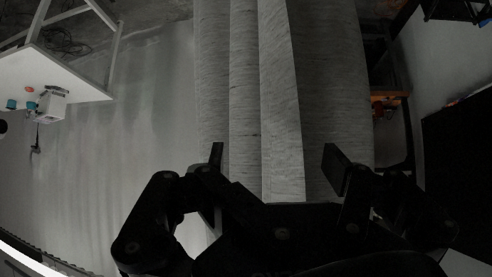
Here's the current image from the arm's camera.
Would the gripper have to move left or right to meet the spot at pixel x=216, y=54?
left
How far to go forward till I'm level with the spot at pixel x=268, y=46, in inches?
2.7 in
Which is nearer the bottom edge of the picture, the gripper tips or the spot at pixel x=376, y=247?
the spot at pixel x=376, y=247
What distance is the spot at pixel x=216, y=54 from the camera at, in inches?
14.6 in
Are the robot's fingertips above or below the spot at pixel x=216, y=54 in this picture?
below
